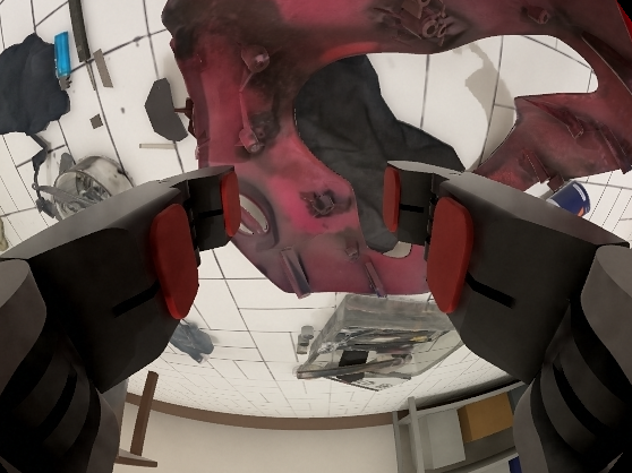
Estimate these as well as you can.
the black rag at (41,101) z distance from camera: 17.9 cm
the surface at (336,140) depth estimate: 28.1 cm
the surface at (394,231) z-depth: 14.1 cm
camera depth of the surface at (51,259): 3.5 cm
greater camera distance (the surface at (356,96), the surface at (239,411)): the surface at (239,411)
